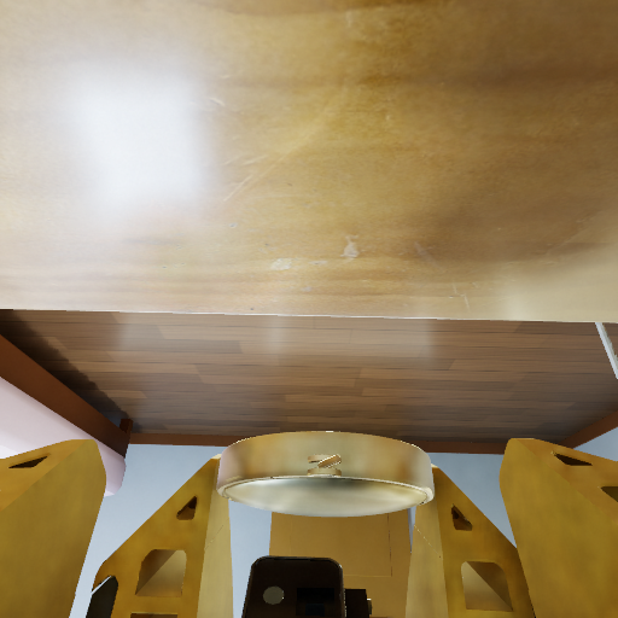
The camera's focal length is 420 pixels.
checking depth order, the spot at column 551, row 538 or the spot at column 413, row 461 nearer the camera?

the spot at column 551, row 538

checking depth order, the spot at column 208, row 70 or the round gold tin at column 372, row 473 nearer the camera?

the round gold tin at column 372, row 473

checking depth order, the spot at column 471, row 35 or the spot at column 30, row 474 nearer the camera?

the spot at column 30, row 474

Let me know whether the spot at column 554, row 239 is farther from the camera than 300mm.

no

The spot at column 554, row 239 is how far from the round gold tin at column 372, row 473?

136mm

Need depth of the spot at column 606, row 273 from the camera.

188mm

